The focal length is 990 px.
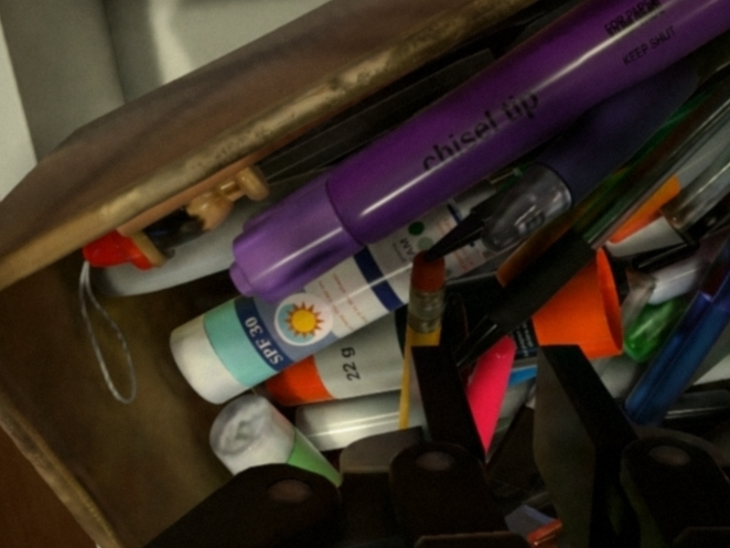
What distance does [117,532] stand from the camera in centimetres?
20.3

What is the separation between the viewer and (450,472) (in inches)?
4.75

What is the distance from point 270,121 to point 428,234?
7.5 centimetres

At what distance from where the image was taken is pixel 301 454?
259 mm

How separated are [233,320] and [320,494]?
13.4 centimetres

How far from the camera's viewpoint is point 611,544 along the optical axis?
0.132 meters

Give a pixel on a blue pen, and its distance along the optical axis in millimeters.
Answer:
(702, 319), 247 millimeters

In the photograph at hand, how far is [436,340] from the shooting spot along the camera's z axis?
0.220m

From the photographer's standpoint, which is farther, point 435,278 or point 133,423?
point 133,423

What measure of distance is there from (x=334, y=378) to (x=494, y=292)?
0.049 m

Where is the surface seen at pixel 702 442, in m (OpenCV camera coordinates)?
(0.048, 0.024, 0.140)

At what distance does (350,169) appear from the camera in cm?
20.5

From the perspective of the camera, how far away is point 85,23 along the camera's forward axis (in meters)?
0.333

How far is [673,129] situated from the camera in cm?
21.7

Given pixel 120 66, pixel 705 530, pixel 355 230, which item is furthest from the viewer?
pixel 120 66

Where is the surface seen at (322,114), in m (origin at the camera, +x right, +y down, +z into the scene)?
(-0.007, -0.027, 0.169)

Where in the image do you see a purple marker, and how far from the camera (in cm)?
(506, 108), 19.4 cm

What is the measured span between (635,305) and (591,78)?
87mm

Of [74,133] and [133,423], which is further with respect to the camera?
[74,133]
